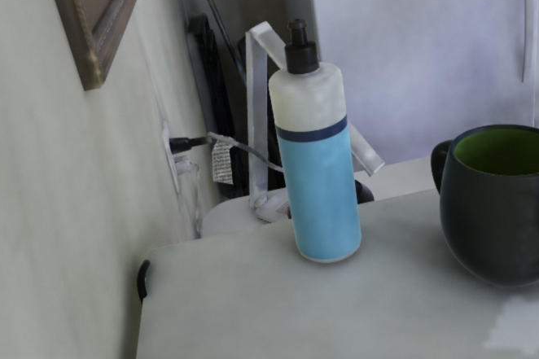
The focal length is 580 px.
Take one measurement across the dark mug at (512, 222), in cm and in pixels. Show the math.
True size ≈ 12.9 cm
Edges: (495, 124), (523, 285)
Size in pixels = √((523 − 495)² + (285 − 124)²) = 163 px
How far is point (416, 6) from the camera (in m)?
1.764
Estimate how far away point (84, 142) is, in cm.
47.9
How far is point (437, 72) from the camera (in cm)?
186.8
